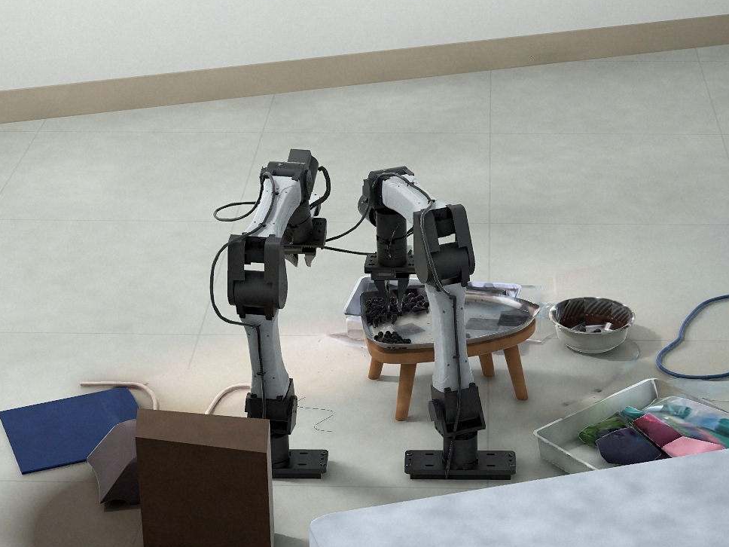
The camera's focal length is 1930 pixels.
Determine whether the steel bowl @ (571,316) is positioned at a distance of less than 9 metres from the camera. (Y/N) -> Y
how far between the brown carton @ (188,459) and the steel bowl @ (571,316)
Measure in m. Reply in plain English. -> Roughly 1.12 metres.
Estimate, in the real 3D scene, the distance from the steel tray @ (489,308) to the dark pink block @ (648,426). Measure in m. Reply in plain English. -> Roughly 0.40 metres.
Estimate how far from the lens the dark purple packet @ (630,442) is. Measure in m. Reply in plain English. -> 3.50 metres or so.
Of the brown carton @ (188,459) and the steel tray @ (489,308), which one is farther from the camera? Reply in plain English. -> I think the steel tray.
